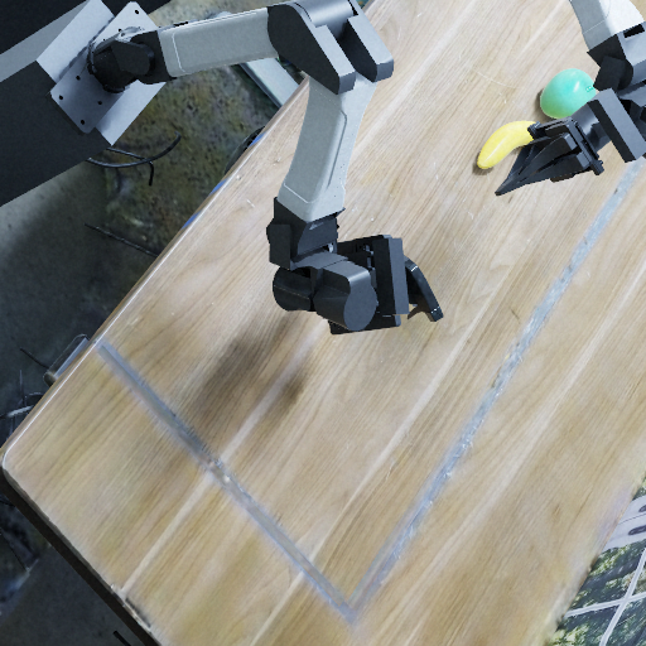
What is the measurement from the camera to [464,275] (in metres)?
3.44

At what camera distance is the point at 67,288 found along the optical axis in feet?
13.49

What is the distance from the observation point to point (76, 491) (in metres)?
2.96

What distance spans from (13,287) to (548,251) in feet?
3.09

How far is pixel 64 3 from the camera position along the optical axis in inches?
148.45

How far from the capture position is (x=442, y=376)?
3371 millimetres

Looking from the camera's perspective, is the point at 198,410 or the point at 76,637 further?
the point at 76,637

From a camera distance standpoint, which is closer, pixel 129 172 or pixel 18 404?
pixel 18 404

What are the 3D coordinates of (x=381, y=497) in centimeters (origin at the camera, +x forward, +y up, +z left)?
(325.0, -22.3, -7.5)

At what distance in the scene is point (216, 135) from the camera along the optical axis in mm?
4394

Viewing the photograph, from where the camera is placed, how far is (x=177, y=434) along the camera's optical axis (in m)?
3.07

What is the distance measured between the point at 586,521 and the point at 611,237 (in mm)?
435

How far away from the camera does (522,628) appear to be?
10.975 ft

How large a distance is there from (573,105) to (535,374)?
0.39m

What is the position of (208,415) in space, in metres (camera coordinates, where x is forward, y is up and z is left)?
(3.109, -0.113, 0.139)

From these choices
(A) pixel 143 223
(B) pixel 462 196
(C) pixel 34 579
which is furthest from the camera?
(A) pixel 143 223

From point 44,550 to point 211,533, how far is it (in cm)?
94.4

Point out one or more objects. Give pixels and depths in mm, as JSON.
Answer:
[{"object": "yellow toy banana", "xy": [492, 150], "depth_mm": 3502}]
